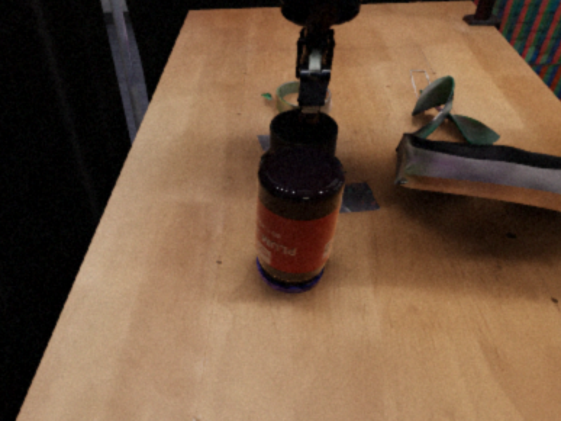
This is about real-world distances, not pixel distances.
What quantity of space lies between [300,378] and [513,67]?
0.65 m

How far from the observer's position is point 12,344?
71.0 cm

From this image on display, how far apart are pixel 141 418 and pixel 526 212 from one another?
45.4 centimetres

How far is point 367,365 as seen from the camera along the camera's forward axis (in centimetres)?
41.3

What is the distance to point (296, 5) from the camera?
41.8cm

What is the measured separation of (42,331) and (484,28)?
3.337ft

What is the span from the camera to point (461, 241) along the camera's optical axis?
525 mm

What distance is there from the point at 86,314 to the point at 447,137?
0.51 meters

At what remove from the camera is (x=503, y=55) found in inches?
33.16

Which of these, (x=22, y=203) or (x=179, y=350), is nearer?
(x=179, y=350)

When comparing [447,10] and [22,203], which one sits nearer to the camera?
[22,203]

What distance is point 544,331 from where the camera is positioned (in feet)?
1.50

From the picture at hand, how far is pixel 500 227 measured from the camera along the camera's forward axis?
0.55 meters

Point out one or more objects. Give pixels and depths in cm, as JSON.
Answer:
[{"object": "plum jam jar", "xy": [302, 224], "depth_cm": 38.3}]

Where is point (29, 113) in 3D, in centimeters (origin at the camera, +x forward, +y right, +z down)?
(76.7, -48.5, -18.5)

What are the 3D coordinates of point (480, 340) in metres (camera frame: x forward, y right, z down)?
(0.443, 0.159, 0.108)

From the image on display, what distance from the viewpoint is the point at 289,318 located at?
0.44m

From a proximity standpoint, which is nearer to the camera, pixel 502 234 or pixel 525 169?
pixel 525 169
